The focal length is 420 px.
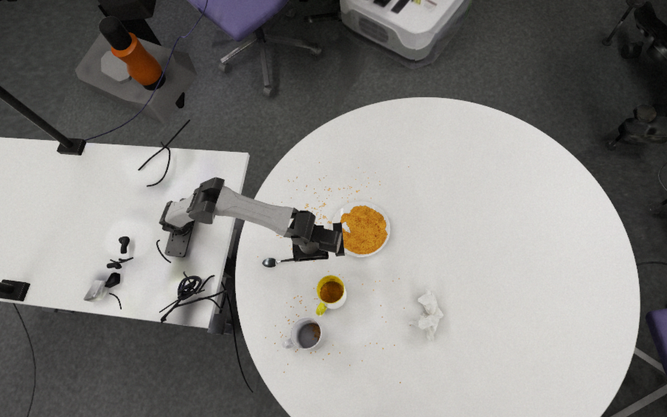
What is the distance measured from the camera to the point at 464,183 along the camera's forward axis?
138.5 centimetres

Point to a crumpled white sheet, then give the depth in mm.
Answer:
(432,313), 1218 mm

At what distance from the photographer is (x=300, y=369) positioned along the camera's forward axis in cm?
122.0

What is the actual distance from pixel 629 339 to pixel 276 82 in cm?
208.8

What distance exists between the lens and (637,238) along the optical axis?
1971 mm

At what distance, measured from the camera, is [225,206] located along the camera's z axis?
0.998m

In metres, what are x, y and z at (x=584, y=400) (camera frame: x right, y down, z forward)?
(0.659, 0.505, 1.118)

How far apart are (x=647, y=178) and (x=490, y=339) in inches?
58.23

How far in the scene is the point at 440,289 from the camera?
4.151ft

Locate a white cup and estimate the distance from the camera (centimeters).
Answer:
[328,288], 126.3 centimeters

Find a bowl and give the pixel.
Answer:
(345, 210)

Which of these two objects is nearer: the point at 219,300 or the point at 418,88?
the point at 219,300

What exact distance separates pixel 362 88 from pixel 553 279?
5.117 ft

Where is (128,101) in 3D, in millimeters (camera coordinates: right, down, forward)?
(-1186, -620, 2431)

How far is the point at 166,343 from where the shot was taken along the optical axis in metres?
2.001

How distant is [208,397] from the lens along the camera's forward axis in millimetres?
1894

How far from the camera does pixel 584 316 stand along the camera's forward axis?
47.08 inches

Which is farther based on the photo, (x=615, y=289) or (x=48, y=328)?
(x=48, y=328)

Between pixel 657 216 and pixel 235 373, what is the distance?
2095 mm

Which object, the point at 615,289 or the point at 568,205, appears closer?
the point at 615,289
